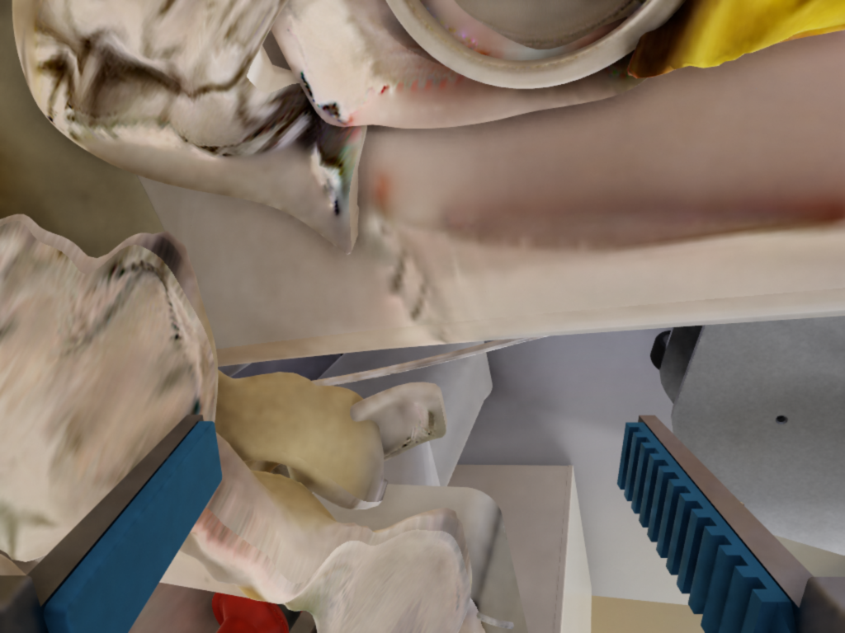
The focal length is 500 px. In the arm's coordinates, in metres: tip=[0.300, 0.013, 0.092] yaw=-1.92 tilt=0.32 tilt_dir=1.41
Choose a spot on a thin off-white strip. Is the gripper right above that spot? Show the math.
Thin off-white strip: at (380, 373)
Going straight down, the gripper lands at: (497, 307)
Gap right in the image ≈ -0.072 m
Gap up in the image ≈ -0.066 m
Image right, in the arm's axes = (cos(yaw), sin(yaw)) = (cos(-1.92), sin(-1.92)) = (-0.342, -0.940)
Image up, in the arm's axes = (-sin(yaw), cos(yaw)) = (0.940, -0.342)
Move = gap right · image right + gap up · image up = -0.072 · (-0.342, -0.940) + (-0.066) · (0.940, -0.342) = (-0.037, 0.090) m
Goal = tip + move = (0.300, 0.013) + (-0.037, 0.090) = (0.263, 0.103) m
Distance to move = √((-0.037)² + 0.090²) = 0.097 m
Lined up (within 0.02 m)? 0.097 ≥ 0.02, so no
